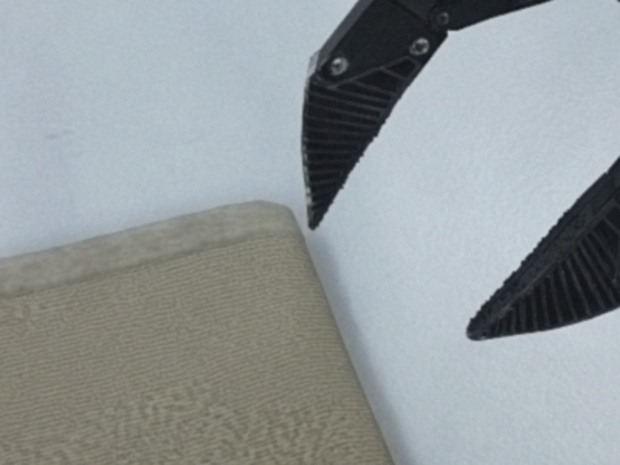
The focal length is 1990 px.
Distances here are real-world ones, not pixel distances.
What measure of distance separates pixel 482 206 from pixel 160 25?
170mm

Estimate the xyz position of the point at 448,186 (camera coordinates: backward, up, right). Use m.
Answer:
(-0.820, 0.019, 0.057)

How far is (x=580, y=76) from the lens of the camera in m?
0.862

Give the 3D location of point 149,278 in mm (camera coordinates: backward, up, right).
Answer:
(-764, -17, -61)

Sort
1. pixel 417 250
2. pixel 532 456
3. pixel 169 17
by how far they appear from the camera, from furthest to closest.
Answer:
1. pixel 169 17
2. pixel 417 250
3. pixel 532 456

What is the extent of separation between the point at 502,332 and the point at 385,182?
0.192 m

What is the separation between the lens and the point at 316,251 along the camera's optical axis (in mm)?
797

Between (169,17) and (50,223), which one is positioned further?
(169,17)

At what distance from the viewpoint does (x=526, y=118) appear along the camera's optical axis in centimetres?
84.6

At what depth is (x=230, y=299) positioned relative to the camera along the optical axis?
758mm

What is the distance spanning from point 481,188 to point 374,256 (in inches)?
2.28

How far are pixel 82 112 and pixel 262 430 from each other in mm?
186

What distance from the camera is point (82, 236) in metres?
0.800

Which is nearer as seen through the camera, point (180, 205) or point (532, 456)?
point (532, 456)

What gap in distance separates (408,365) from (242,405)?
70 millimetres

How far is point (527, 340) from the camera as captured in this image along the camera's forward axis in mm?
771

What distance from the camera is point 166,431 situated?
0.729 meters

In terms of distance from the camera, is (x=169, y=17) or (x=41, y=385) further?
(x=169, y=17)

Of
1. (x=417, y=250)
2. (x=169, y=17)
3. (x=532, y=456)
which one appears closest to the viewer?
(x=532, y=456)

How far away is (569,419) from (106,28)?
0.276 meters

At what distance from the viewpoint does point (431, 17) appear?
597 millimetres

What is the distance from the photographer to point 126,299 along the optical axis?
759 mm

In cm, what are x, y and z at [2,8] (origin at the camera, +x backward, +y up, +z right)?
(-88.1, 9.9, -13.6)
